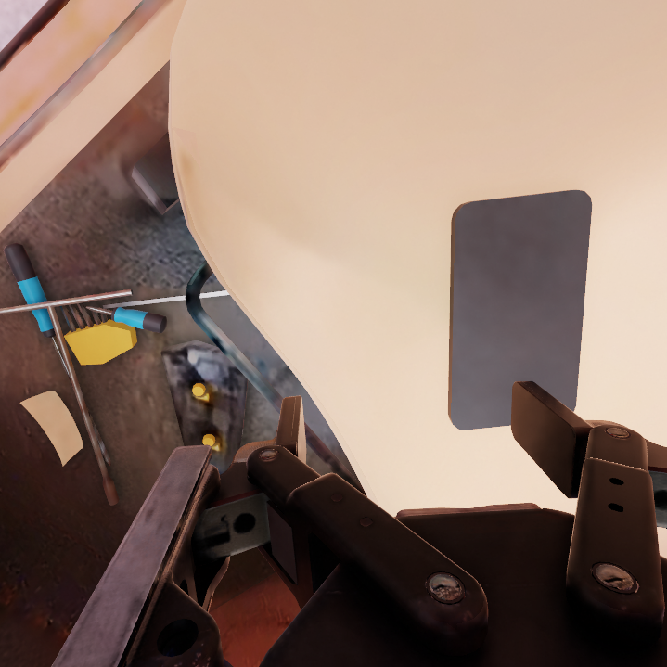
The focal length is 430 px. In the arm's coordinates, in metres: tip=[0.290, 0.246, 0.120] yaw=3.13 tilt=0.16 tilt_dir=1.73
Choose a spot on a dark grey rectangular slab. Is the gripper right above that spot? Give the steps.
Dark grey rectangular slab: pixel (540, 259)
Spot straight below the gripper: (373, 330)
Error right in the picture: about 0.082 m
Error up in the picture: about 0.034 m
Picture right, in the arm's axes = (cos(yaw), sin(yaw)) = (cos(3.13), sin(3.13)) = (-1.000, 0.012)
Picture up, in the arm's axes = (-sin(yaw), cos(yaw)) = (-0.012, -1.000)
Move = error right * picture right + error up * picture up = 0.082 * (-1.000, 0.012) + 0.034 * (-0.012, -1.000) = (-0.082, -0.033) m
Goal = tip + move = (0.290, 0.246) + (-0.082, -0.033) = (0.208, 0.213) m
Distance to move = sqrt((-0.082)^2 + (-0.033)^2) = 0.088 m
Lined up (within 0.02 m)? 0.088 >= 0.02, so no
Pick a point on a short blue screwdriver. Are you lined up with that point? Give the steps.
Short blue screwdriver: pixel (141, 319)
Spot straight below the gripper: (373, 330)
Error right in the picture: about -0.221 m
Error up in the picture: about -0.072 m (measured in the arm's xy plane; from this camera angle, the point appears above the landing spot)
Picture right, in the arm's axes = (cos(yaw), sin(yaw)) = (cos(3.13), sin(3.13)) = (-1.000, 0.012)
Picture up, in the arm's axes = (-sin(yaw), cos(yaw)) = (-0.012, -1.000)
Move = error right * picture right + error up * picture up = -0.221 * (-1.000, 0.012) + (-0.072) * (-0.012, -1.000) = (0.222, 0.069) m
Goal = tip + move = (0.290, 0.246) + (0.222, 0.069) = (0.512, 0.315) m
Distance to move = sqrt(0.222^2 + 0.069^2) = 0.232 m
Lined up (within 0.02 m)? 0.232 >= 0.02, so no
